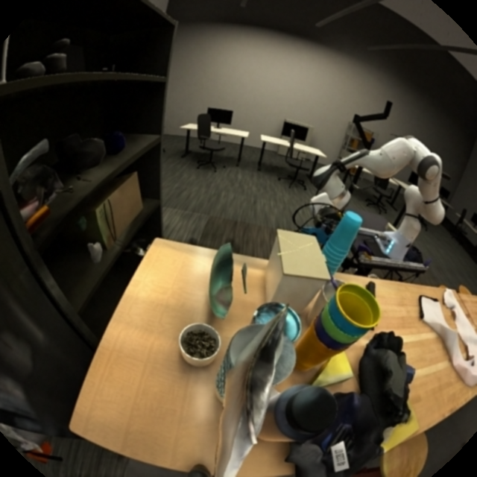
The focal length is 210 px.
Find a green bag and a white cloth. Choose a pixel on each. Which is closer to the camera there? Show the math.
Green bag: at (218, 294), depth ≈ 36.7 cm
White cloth: at (428, 312), depth ≈ 56.0 cm
Comparison: 36.7 < 56.0
Closer: green bag
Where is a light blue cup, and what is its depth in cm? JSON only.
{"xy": [336, 244], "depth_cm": 55.6}
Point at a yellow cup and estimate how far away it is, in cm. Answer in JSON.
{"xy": [364, 314], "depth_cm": 30.4}
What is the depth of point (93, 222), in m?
0.758
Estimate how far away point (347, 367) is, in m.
0.361
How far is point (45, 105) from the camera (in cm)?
51.9
